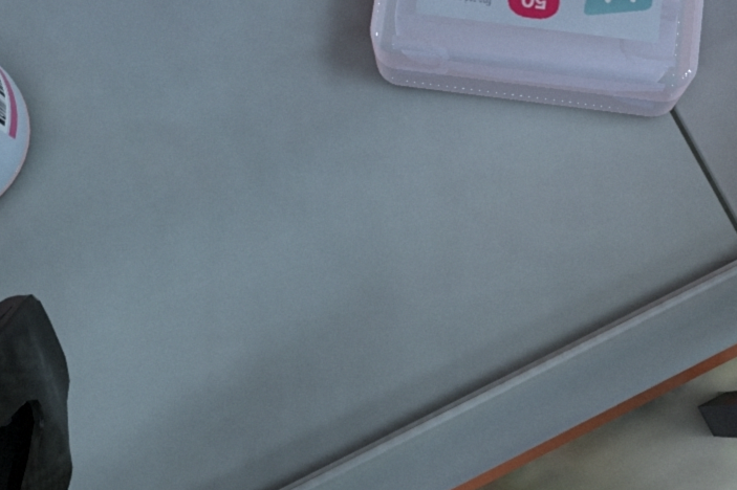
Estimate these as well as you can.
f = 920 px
**Hey, is the hand aimed at the surface at column 640, row 31 to within about 2.7cm?
A: Yes
B: No**
B

**Depth reading at the surface at column 640, row 31?
A: 12.1cm
B: 77.8cm
C: 22.5cm
D: 41.9cm**
C

